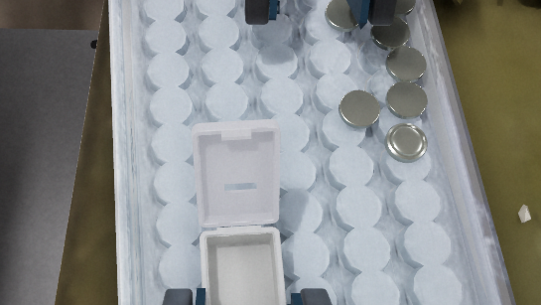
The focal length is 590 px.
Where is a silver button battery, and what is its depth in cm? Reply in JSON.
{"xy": [361, 108], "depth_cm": 16.4}
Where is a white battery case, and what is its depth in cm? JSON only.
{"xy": [239, 259], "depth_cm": 14.4}
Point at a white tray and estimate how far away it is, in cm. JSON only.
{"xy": [458, 195], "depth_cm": 16.0}
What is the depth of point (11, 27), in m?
1.028
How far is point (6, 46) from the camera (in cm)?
69.3
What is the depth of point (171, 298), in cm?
12.7
